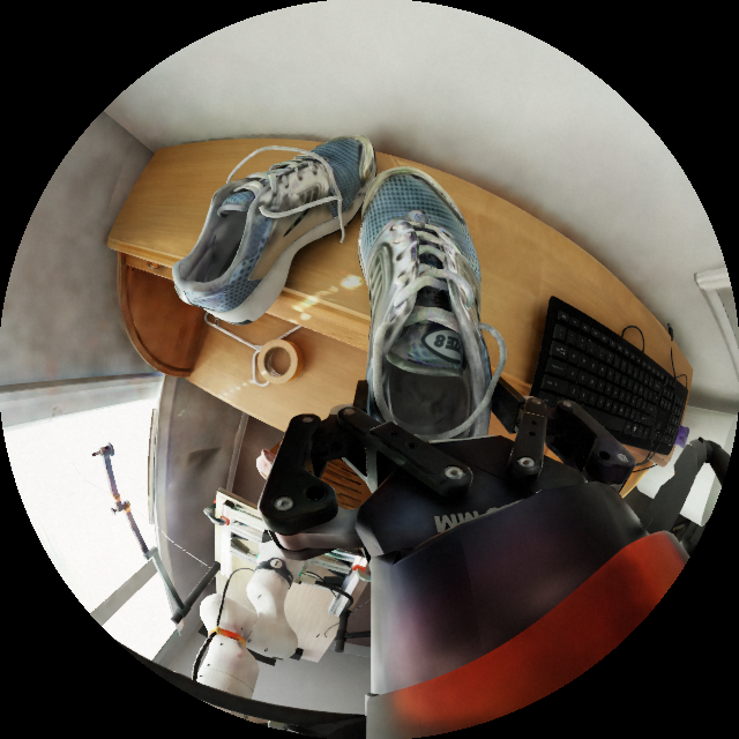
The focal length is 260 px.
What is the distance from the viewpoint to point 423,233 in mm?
151

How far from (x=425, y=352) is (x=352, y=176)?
20.8 cm

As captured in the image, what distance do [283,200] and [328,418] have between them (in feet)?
0.572

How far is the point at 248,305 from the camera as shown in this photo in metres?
0.229

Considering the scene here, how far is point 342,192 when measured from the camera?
8.27 inches

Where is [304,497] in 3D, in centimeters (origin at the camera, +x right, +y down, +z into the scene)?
(-1.9, 3.7, 6.6)

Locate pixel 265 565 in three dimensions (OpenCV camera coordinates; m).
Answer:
(-0.297, 0.556, 0.536)

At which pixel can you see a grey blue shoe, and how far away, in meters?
(423, 361), 0.126 meters

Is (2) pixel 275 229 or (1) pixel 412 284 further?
(2) pixel 275 229

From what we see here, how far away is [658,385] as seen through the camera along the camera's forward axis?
216mm

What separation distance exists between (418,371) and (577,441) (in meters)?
0.089

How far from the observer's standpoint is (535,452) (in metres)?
0.071

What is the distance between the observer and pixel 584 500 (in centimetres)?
3.0

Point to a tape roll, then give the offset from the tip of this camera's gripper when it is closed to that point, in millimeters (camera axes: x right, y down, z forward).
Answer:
(262, 357), offset (-324, -43, 474)

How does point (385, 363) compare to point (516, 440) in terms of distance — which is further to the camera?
point (385, 363)

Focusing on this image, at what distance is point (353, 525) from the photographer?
0.215 ft

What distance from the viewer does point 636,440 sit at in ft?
0.762

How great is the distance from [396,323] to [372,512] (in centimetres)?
8.5

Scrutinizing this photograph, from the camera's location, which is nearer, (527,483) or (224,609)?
(527,483)
